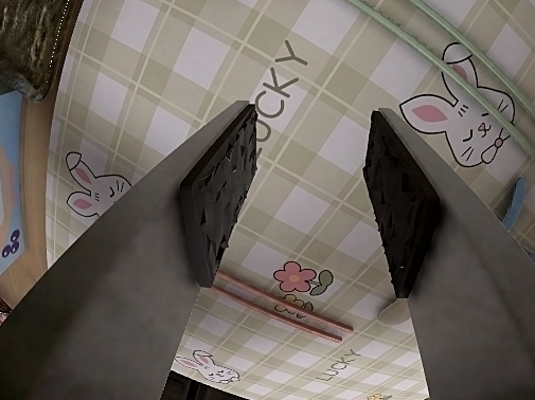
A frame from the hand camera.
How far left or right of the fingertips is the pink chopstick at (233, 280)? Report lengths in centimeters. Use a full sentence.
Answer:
Seen from the wrist camera, the pink chopstick at (233, 280) is offset from the fingertips by 7 centimetres to the left.
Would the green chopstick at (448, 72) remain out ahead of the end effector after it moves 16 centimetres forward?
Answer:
no
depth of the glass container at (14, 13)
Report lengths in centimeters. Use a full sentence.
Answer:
Seen from the camera, the glass container lies at a depth of 19 centimetres.
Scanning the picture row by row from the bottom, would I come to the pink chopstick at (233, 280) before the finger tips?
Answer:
Yes.
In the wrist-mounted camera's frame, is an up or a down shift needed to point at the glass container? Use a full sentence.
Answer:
Judging by the wrist camera, the tool tip reaches alignment with the glass container by moving up.
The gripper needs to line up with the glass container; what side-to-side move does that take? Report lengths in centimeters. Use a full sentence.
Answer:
Compared with the fingertips, the glass container sits off to the side by 31 centimetres to the left.
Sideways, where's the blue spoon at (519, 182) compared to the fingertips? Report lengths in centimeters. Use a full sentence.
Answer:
The lateral move that lines the hand up with the blue spoon at (519, 182) is 18 centimetres to the right.
